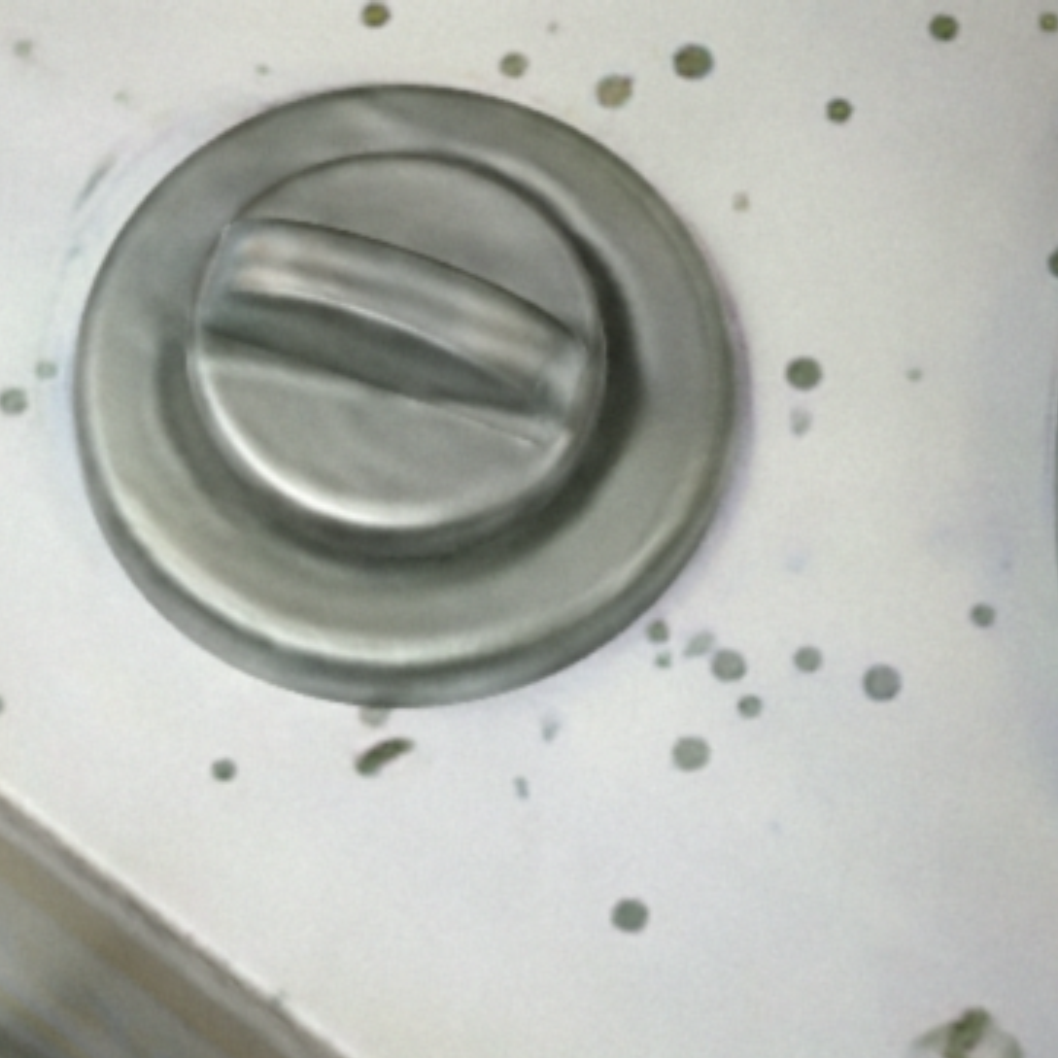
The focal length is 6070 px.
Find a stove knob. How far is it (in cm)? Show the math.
Location: (426, 426)
Edge pixels: (187, 355), (606, 355)
Apparent size = 606 - 187 = 419 px
Physical size ≈ 3.3 cm
Depth = focal length × physical size / apparent size = 6070 × 3.3 / 419 = 47.8 cm
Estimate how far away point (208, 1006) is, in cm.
50.7
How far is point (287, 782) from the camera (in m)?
0.48
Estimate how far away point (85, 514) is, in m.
0.49
